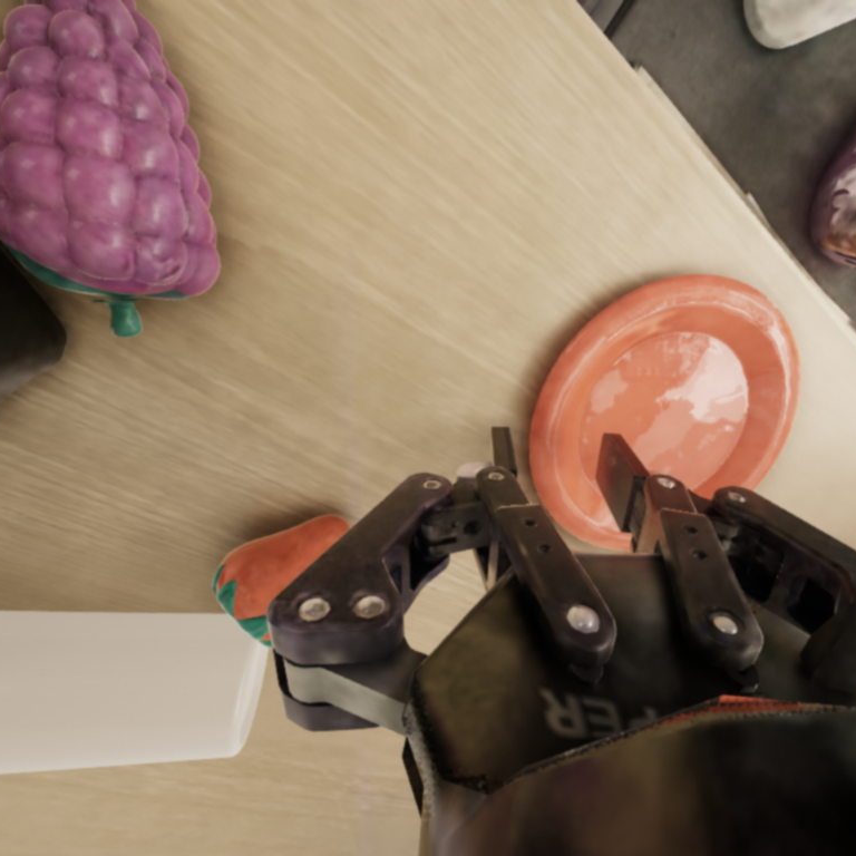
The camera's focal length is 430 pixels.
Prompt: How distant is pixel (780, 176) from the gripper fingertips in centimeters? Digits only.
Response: 34.0

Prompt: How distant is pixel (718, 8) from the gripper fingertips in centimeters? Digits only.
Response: 33.9

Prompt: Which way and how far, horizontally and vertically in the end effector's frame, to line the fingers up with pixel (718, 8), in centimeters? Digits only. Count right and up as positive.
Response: 13.4, 22.1

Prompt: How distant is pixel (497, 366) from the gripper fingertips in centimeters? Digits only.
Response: 4.1

